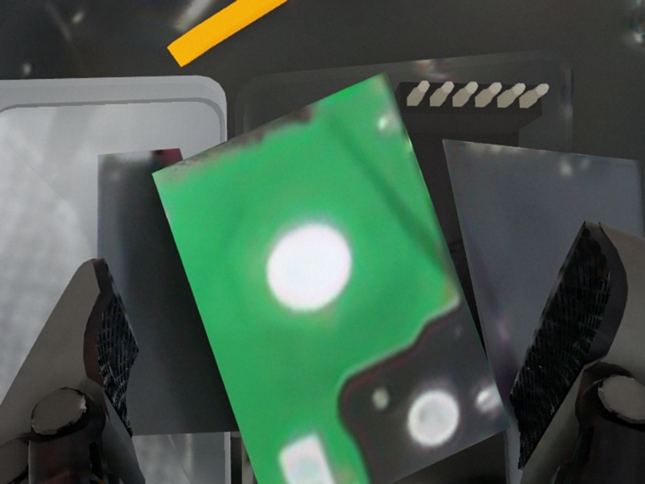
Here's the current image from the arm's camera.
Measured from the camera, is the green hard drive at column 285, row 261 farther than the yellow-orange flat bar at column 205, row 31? No
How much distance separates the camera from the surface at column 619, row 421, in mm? 71mm
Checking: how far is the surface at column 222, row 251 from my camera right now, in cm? 13.1cm
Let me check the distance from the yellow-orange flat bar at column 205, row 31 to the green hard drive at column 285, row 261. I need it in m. 0.108m
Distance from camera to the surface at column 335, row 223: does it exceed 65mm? Yes
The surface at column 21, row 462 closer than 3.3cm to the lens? No
